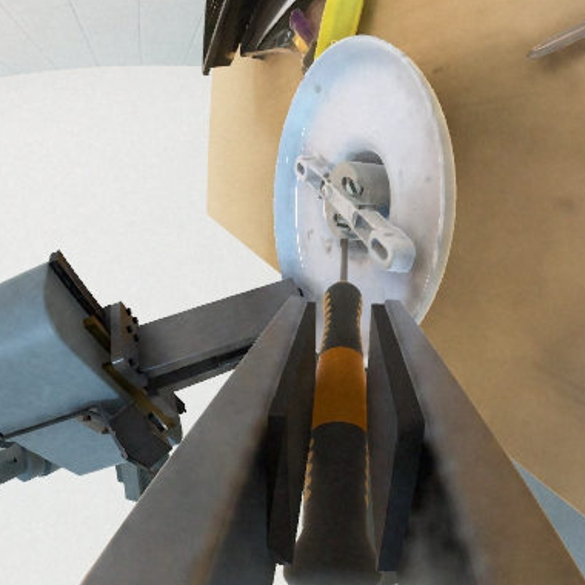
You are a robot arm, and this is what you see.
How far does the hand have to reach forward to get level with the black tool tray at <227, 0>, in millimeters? I'd say 229 mm.
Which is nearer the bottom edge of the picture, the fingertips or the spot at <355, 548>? The spot at <355, 548> is nearer the bottom of the picture than the fingertips.
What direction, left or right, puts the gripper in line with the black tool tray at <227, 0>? It's left for the black tool tray at <227, 0>.
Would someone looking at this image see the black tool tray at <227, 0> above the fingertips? Yes.
